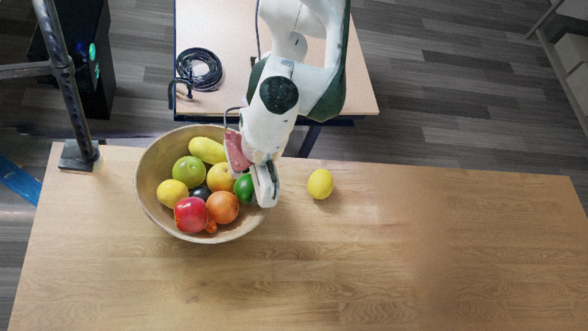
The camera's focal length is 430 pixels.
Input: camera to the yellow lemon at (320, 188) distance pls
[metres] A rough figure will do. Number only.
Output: 1.11
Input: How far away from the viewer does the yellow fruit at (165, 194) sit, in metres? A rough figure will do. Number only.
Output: 0.96
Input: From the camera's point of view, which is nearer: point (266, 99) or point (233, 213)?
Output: point (266, 99)
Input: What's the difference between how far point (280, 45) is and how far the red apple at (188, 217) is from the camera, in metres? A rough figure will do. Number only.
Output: 0.36
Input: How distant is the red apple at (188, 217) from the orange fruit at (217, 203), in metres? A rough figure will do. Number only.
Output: 0.08
